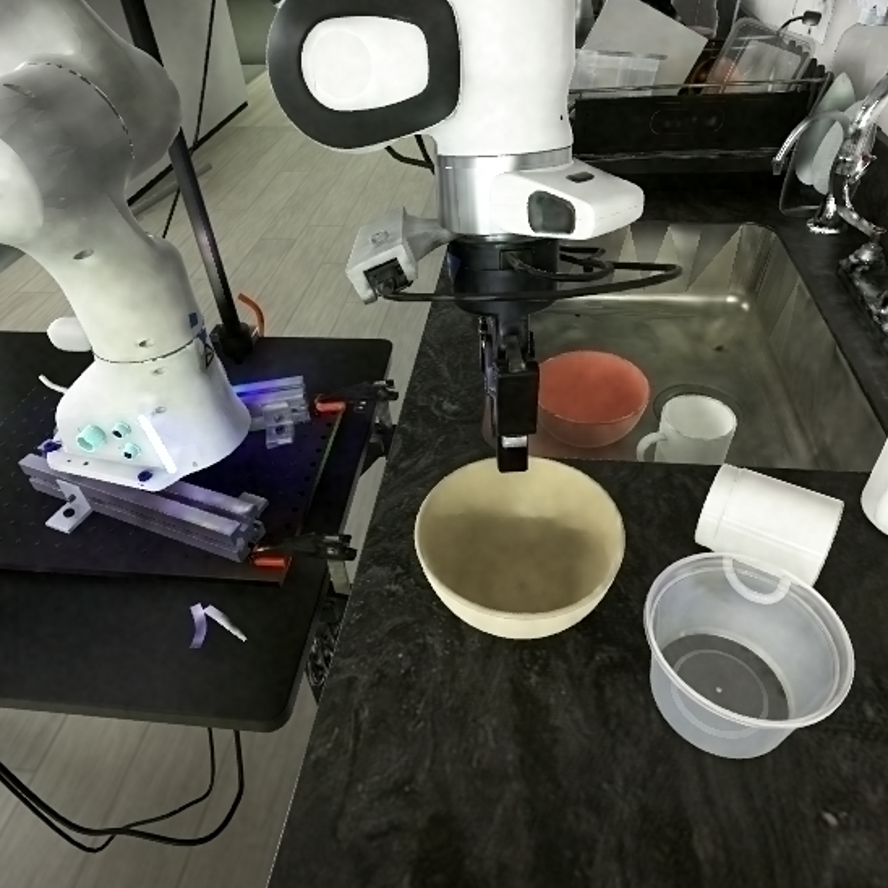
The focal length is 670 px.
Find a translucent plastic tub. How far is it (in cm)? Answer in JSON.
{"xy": [741, 611], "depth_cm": 46.2}
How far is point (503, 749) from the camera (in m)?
0.431
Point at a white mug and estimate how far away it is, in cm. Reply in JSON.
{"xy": [683, 417], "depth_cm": 79.2}
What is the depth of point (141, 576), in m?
0.696
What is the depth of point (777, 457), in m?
0.814
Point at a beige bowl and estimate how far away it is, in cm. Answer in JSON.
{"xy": [559, 535], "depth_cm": 53.5}
